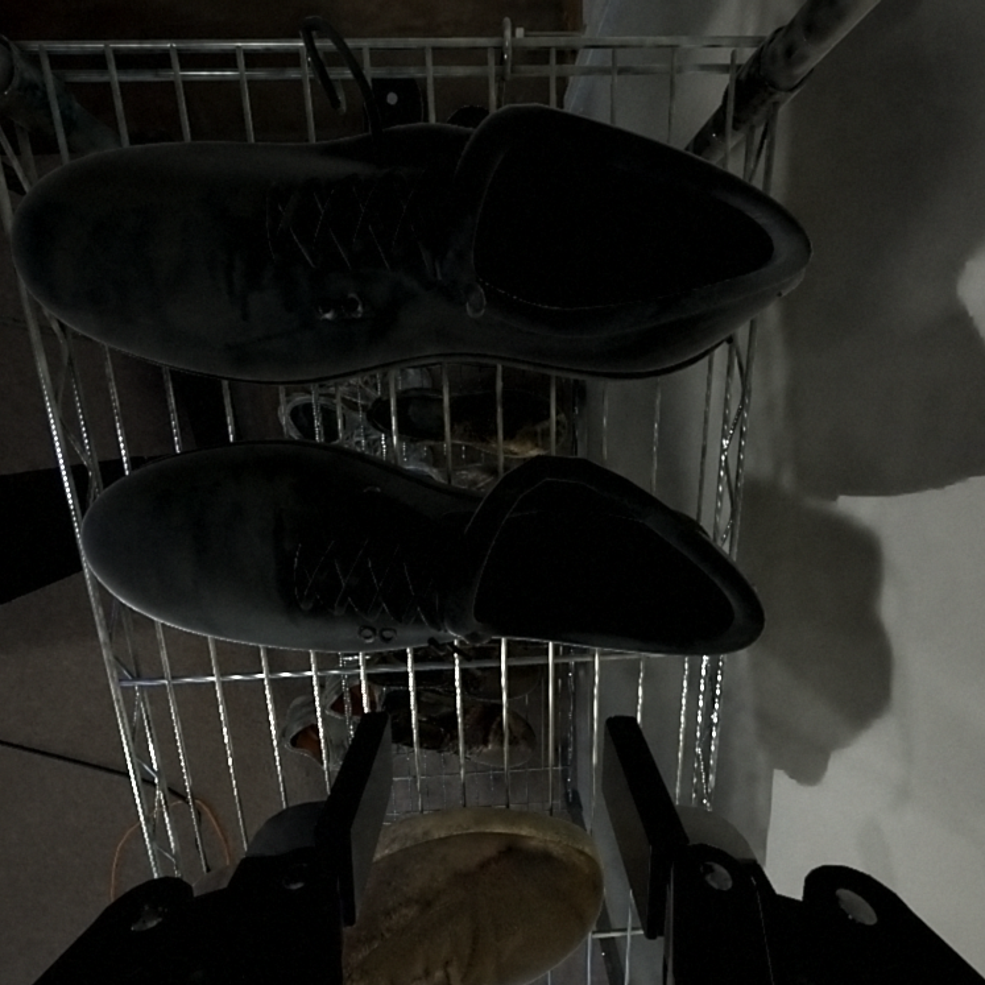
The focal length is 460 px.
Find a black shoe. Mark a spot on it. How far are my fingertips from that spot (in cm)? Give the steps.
Where the fingertips would meet: pixel (499, 733), depth ≈ 12.2 cm
Black shoe: pixel (335, 247), depth ≈ 15.6 cm
Forward = object depth - fingertip depth = 15.6 - 12.2 = 3.4 cm
Right of the fingertips ≈ -5.5 cm
Down from the fingertips ≈ -14.8 cm
Distance = √(forward² + right² + down²) = √(3.4² + (-5.5)² + (-14.8)²) = 16.2 cm
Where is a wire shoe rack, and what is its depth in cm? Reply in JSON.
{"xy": [572, 802], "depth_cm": 84.1}
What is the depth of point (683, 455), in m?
0.44
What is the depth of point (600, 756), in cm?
83.6
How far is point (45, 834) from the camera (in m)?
0.97
